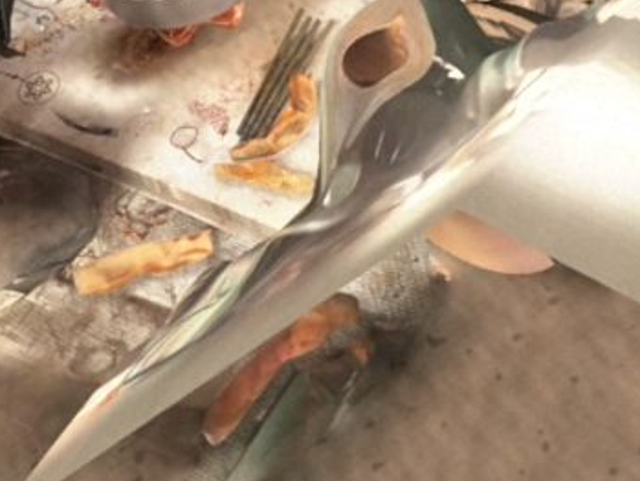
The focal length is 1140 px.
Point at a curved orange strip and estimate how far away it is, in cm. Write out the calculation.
Pixel: (136, 263)
Edges: (75, 285), (210, 239)
Size in pixels = √((210 − 75)² + (285 − 239)²) = 143 px
True size ≈ 9.2 cm
Distance from the camera = focal length × true size / size in pixels = 1140 × 9.2 / 143 = 73.3 cm
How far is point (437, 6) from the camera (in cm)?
53.6
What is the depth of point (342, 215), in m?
0.489
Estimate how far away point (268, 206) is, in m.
0.723
